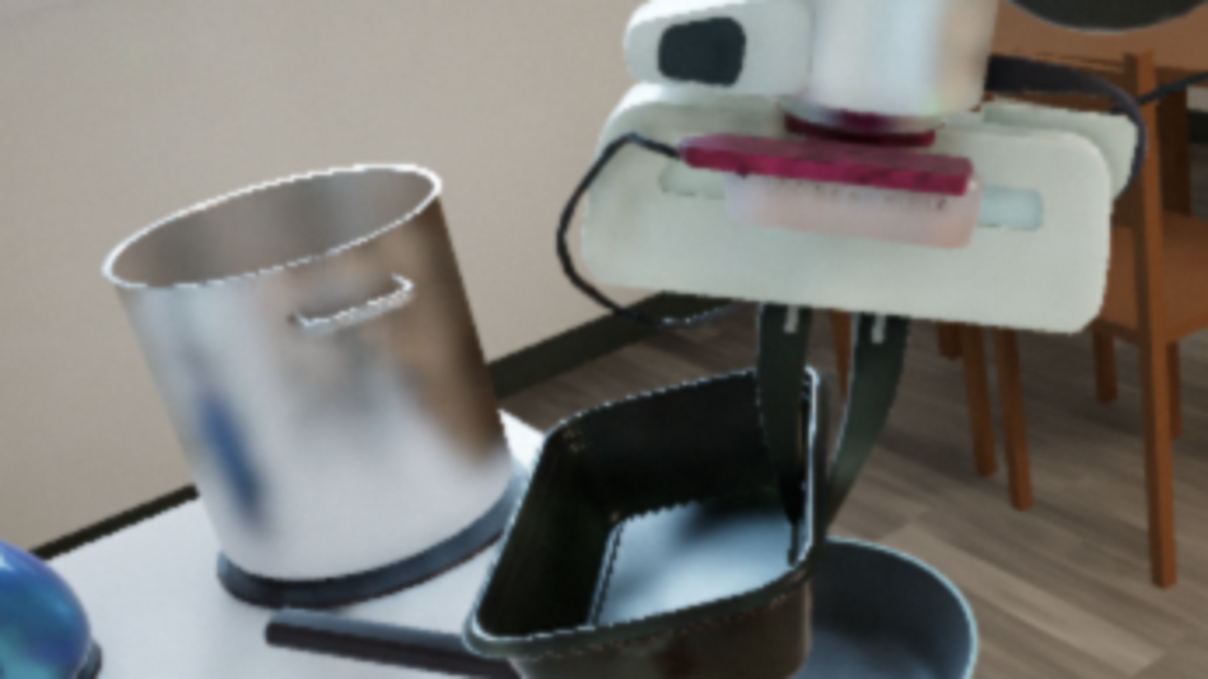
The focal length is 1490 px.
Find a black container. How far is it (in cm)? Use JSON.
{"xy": [677, 596], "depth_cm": 65.2}
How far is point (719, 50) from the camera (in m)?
0.518
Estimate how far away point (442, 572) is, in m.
1.043
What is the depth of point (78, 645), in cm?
97.5
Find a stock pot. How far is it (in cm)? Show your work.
Pixel: (327, 376)
Endpoints: (168, 415), (479, 333)
Size in pixels = sqrt((479 - 168)**2 + (415 - 333)**2) = 322 px
True size ~ 21.6 cm
Depth = focal length * true size / size in pixels = 1490 * 21.6 / 322 = 100.0 cm
